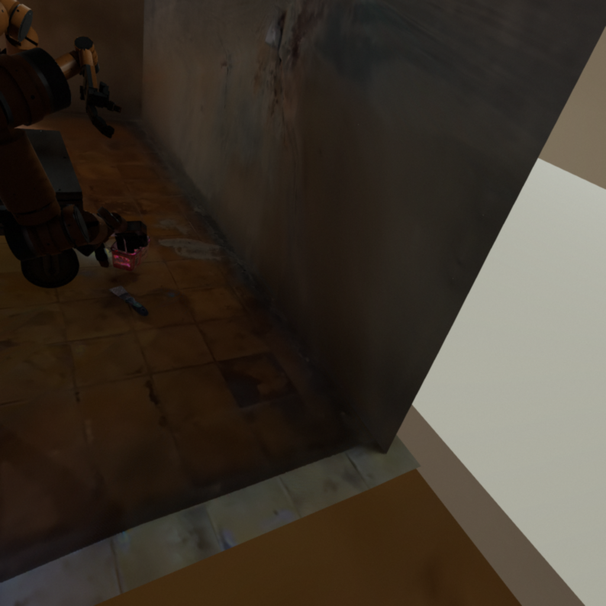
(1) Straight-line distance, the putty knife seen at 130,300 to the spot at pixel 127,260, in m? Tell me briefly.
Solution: Looks like 0.2 metres.
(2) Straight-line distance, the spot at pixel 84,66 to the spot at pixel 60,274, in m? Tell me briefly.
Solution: Looks like 1.0 metres.
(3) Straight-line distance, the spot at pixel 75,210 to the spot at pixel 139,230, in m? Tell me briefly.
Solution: Looks like 0.5 metres.
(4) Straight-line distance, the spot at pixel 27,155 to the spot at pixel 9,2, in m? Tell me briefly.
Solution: Looks like 1.0 metres.
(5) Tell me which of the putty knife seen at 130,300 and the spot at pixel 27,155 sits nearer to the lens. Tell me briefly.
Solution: The spot at pixel 27,155.
